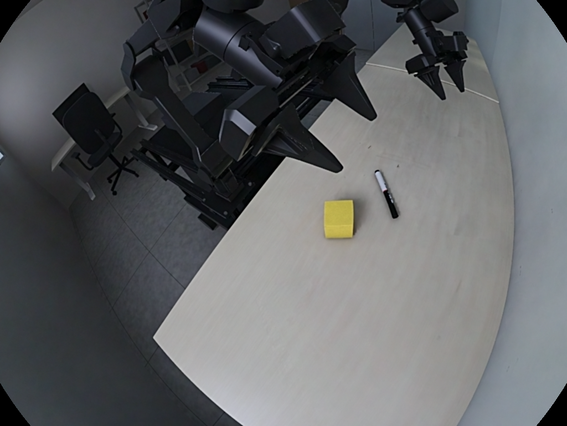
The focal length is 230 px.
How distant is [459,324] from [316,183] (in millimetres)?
484

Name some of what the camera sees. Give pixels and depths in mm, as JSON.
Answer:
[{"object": "yellow cube", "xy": [342, 227], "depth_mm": 452}]

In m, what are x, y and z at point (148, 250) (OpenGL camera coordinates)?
(-1.078, -0.302, -1.577)

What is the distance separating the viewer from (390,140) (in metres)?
0.618

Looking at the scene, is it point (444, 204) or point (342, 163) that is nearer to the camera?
point (444, 204)

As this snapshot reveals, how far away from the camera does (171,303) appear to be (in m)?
1.298

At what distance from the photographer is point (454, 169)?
1.682 feet

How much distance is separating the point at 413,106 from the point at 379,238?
1.857ft

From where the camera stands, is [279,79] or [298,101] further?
[298,101]

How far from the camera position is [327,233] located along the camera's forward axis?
48.2 centimetres

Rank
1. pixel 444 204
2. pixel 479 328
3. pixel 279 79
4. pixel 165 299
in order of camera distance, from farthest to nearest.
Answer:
1. pixel 165 299
2. pixel 444 204
3. pixel 479 328
4. pixel 279 79

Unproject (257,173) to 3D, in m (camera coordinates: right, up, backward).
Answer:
(-0.117, 0.176, -1.000)

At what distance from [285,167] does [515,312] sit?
2.256 feet

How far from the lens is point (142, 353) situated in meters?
1.132

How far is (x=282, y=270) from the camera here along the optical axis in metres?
0.485

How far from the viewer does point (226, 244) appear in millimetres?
553

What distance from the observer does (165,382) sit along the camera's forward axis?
1005 millimetres

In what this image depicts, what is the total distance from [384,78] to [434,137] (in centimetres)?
43.2
